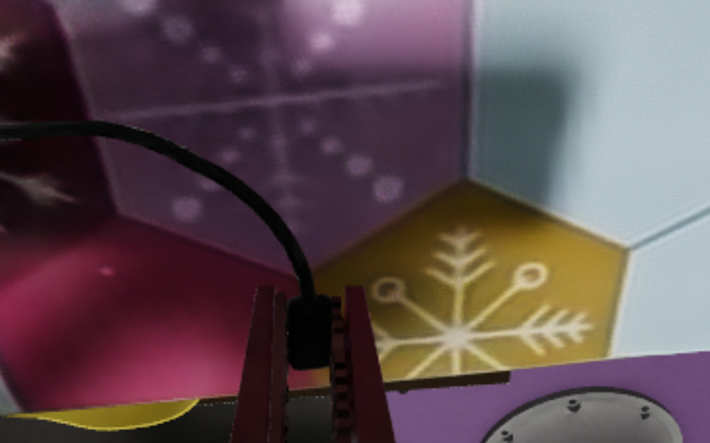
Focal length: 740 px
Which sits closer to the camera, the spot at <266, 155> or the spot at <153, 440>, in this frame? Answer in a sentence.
The spot at <266, 155> is closest.
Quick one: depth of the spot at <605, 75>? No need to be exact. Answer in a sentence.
The camera is 19 centimeters from the spot at <605, 75>.
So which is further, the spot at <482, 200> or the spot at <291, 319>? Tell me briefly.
The spot at <482, 200>, I'd say.
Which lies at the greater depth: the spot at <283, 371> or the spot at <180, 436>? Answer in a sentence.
The spot at <180, 436> is further away.
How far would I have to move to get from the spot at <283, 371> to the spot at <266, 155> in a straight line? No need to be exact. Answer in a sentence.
The distance is about 8 centimeters.
